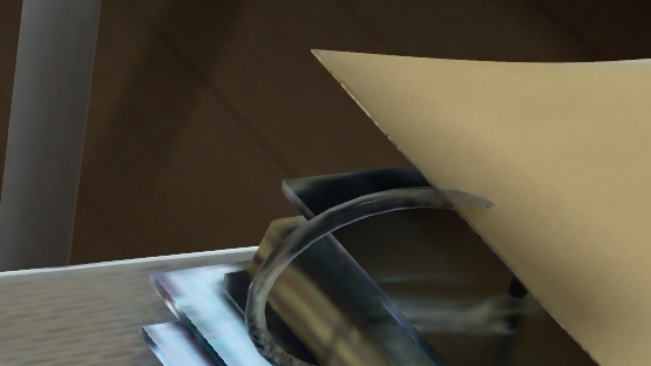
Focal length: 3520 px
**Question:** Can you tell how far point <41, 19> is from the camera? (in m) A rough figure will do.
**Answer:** 1.79

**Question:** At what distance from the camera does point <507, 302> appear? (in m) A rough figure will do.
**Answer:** 0.52

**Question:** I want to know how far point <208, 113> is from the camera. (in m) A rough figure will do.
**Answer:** 2.22

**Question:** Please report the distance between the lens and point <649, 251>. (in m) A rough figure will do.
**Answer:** 0.51

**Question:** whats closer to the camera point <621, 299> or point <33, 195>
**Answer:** point <621, 299>

